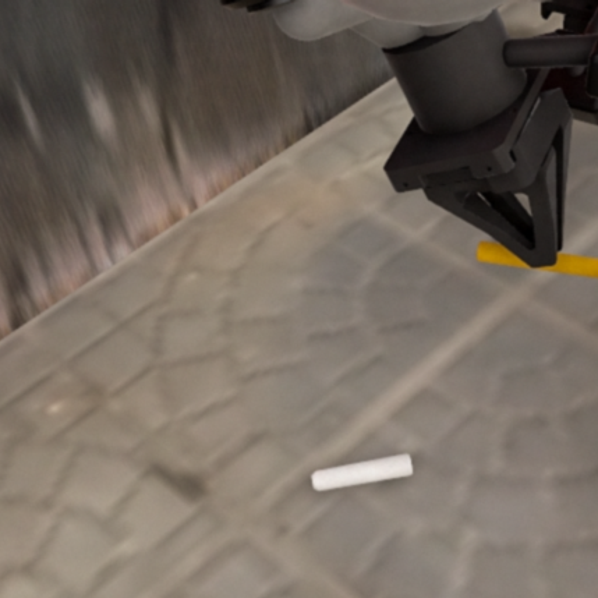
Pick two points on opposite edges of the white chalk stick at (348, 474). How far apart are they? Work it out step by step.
Real span ≈ 5.0 cm
Opposite edges: (312, 481), (410, 464)
Span in pixels = √((410 − 312)² + (481 − 464)²) = 99 px
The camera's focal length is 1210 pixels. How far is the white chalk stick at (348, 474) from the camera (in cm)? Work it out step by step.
Distance = focal length × real span / span in pixels = 1210 × 5.0 / 99 = 61.1 cm
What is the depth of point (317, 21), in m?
0.471
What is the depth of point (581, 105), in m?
0.642
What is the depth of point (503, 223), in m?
0.623
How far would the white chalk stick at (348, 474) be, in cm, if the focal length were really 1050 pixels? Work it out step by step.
Distance = focal length × real span / span in pixels = 1050 × 5.0 / 99 = 53.0 cm
